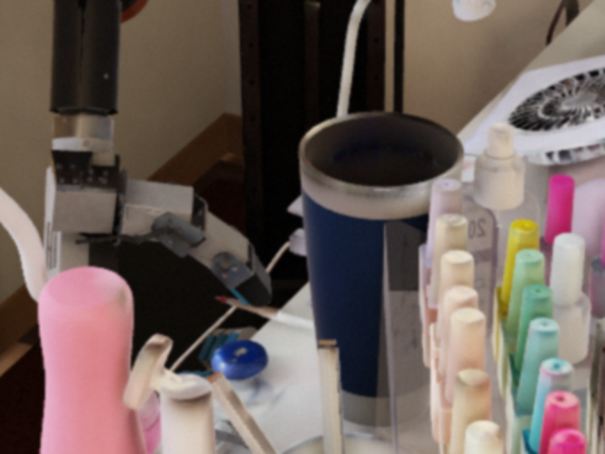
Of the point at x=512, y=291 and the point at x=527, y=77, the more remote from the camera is the point at x=527, y=77.
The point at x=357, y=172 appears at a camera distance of 40.3 in.
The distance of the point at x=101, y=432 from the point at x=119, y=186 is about 11.7 in.
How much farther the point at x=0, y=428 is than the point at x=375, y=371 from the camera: 49.5 in.
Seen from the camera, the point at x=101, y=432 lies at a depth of 31.7 in.
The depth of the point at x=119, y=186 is 42.4 in.
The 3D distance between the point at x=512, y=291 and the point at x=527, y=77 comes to 17.4 in.
